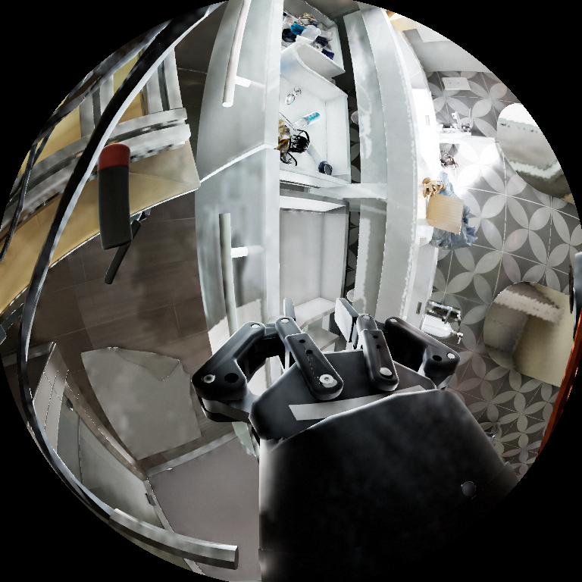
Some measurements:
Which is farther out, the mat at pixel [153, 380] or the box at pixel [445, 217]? mat
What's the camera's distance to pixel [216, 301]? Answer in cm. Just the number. 34.4
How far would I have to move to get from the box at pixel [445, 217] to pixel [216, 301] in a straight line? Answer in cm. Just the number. 52.4
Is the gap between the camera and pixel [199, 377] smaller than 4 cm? no
